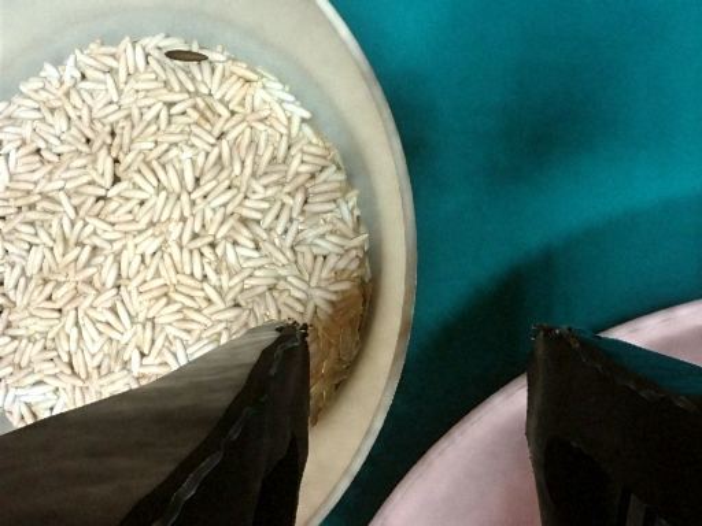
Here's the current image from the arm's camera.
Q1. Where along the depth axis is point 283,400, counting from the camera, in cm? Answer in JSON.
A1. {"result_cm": 6.8}

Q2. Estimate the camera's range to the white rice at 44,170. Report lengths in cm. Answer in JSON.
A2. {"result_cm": 16.7}

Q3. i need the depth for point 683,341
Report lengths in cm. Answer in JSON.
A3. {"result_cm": 14.9}

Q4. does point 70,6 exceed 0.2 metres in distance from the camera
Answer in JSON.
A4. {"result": false}

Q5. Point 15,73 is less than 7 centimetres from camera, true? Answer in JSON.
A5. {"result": false}

